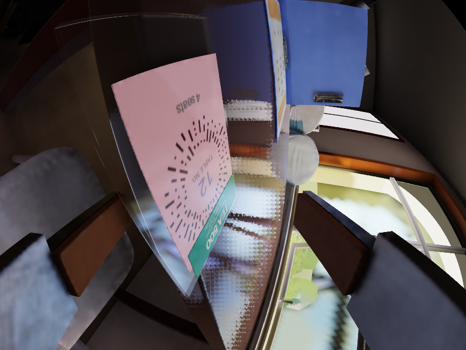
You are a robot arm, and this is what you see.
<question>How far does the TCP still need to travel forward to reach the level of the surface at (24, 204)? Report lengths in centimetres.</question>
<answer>13.9 centimetres</answer>
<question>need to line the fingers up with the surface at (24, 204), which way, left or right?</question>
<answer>left</answer>
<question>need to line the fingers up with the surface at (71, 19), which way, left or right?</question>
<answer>left</answer>
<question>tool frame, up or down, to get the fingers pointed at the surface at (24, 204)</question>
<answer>down</answer>
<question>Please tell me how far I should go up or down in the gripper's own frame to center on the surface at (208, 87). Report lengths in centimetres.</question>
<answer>5.7 centimetres up</answer>
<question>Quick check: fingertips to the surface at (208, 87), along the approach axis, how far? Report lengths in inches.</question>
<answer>1.7 inches</answer>
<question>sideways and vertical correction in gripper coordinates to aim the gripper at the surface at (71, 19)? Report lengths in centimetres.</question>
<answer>16.7 centimetres left; 18.6 centimetres up</answer>
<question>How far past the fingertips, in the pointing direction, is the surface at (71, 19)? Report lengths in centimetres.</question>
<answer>11.9 centimetres</answer>
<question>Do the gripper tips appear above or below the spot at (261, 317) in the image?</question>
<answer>above</answer>
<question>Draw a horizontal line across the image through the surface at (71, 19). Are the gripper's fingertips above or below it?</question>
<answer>below</answer>
